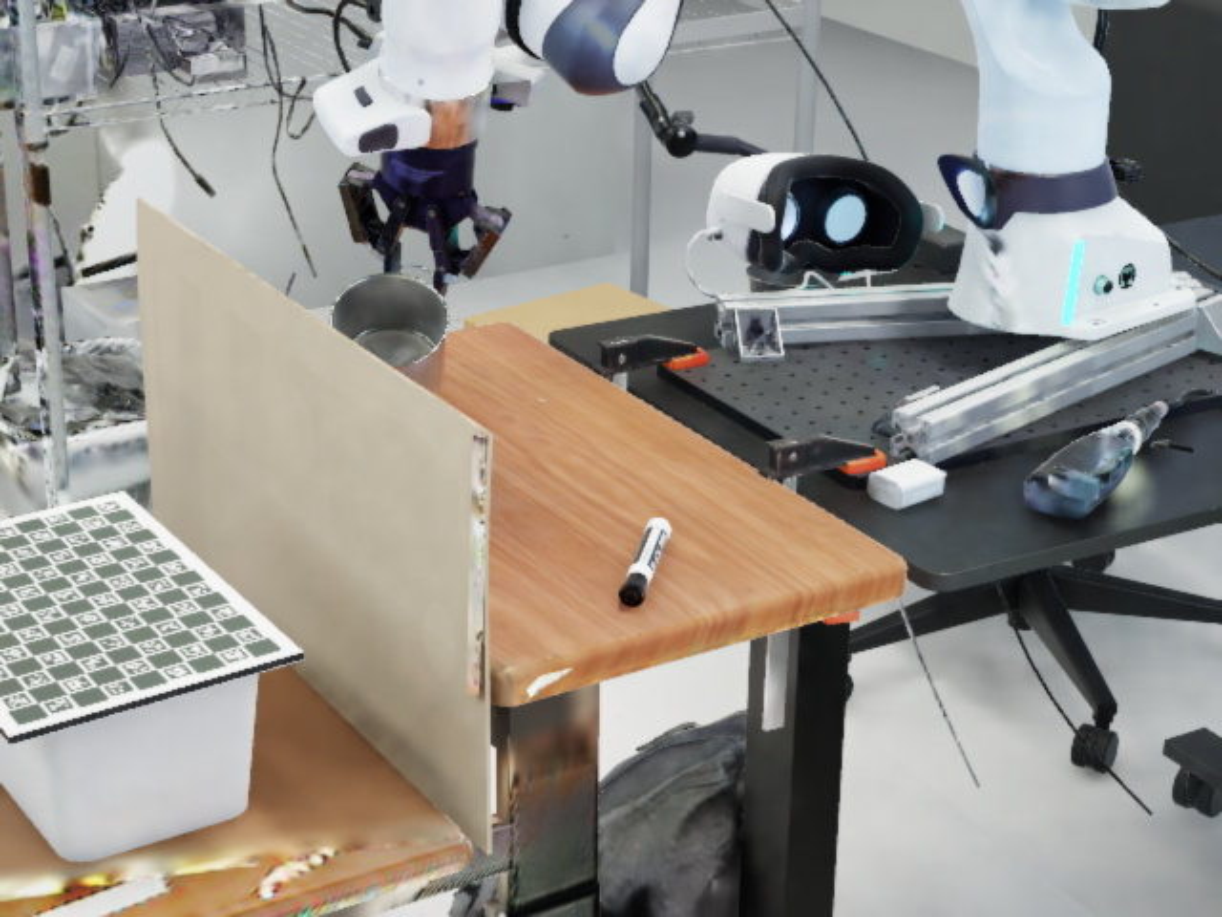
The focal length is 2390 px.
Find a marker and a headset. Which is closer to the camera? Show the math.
Marker: pixel (642, 564), depth ≈ 169.6 cm
Headset: pixel (760, 191), depth ≈ 216.5 cm
Depths: 169.6 < 216.5
Answer: marker
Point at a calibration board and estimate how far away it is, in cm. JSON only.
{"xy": [104, 564], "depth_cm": 168.1}
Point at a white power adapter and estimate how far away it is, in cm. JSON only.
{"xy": [902, 486], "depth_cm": 186.7}
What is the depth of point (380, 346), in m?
1.98
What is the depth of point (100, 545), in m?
1.71
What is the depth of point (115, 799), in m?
1.57
